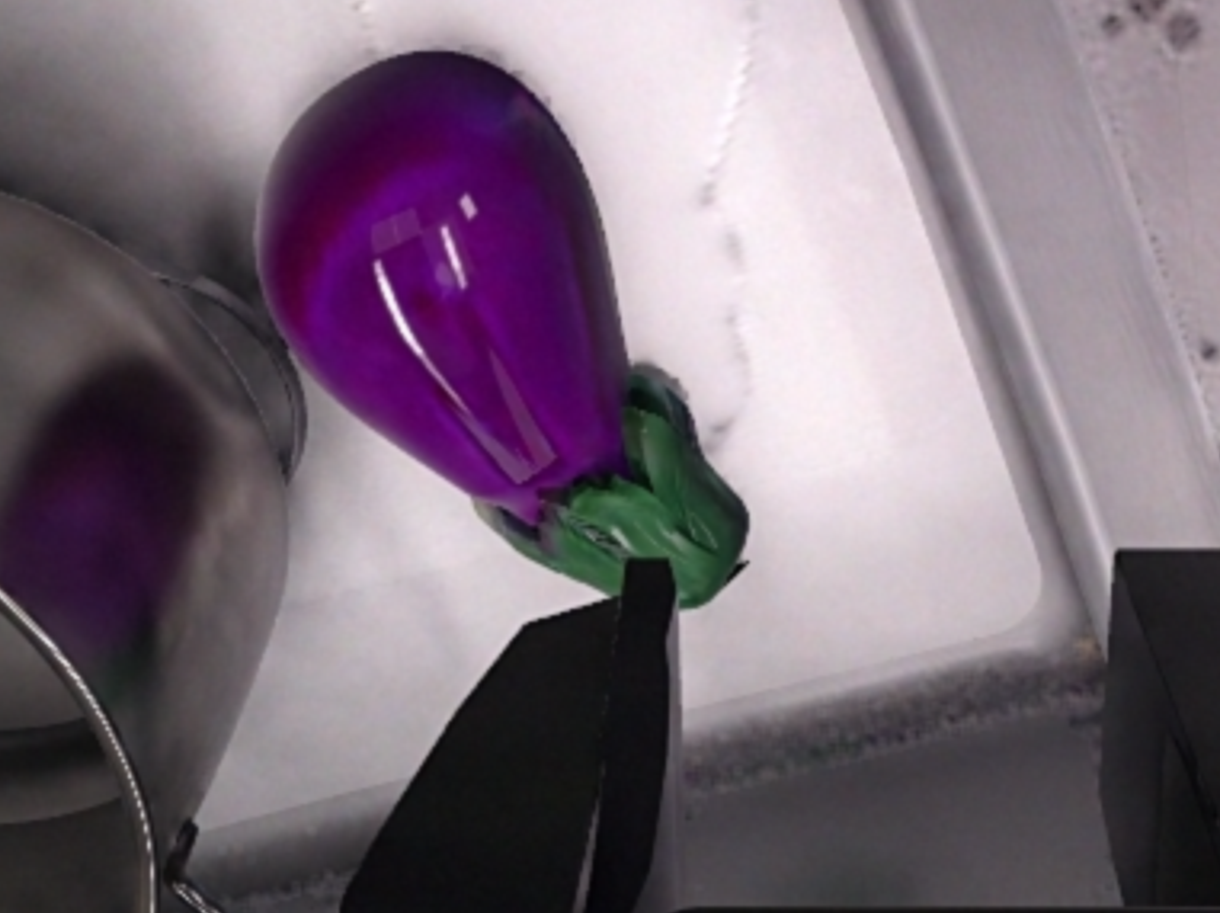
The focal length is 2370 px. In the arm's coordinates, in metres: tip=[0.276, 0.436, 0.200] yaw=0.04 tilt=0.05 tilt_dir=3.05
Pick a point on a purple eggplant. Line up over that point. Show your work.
Purple eggplant: pixel (366, 238)
Where the gripper would land: (916, 109)
Error right in the picture ≈ -0.058 m
Error up in the picture ≈ -0.008 m
Picture right, in the arm's axes = (cos(yaw), sin(yaw)) = (cos(0.04), sin(0.04)) = (0.999, 0.040)
Picture up, in the arm's axes = (-sin(yaw), cos(yaw)) = (-0.040, 0.999)
Move = error right * picture right + error up * picture up = -0.058 * (0.999, 0.040) + (-0.008) * (-0.040, 0.999) = (-0.058, -0.010) m
New position = tip + move = (0.276, 0.436) + (-0.058, -0.010) = (0.218, 0.426) m
Length of the move = sqrt((-0.058)^2 + (-0.010)^2) = 0.059 m
Already lined up (within 0.02 m)? 0.059 >= 0.02, so no
